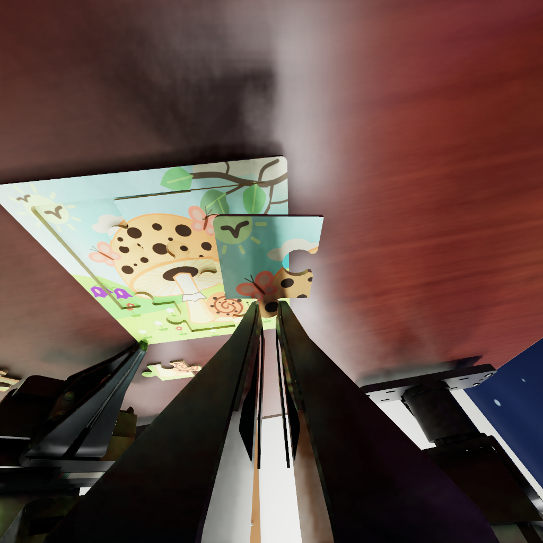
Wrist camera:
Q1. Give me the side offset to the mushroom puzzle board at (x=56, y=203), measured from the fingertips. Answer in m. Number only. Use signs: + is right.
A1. -0.109

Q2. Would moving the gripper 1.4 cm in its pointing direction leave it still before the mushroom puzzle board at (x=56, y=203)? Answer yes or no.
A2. Yes.

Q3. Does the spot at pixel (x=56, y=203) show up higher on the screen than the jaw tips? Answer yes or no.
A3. Yes.

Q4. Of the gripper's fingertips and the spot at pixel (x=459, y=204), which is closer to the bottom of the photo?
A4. The gripper's fingertips.

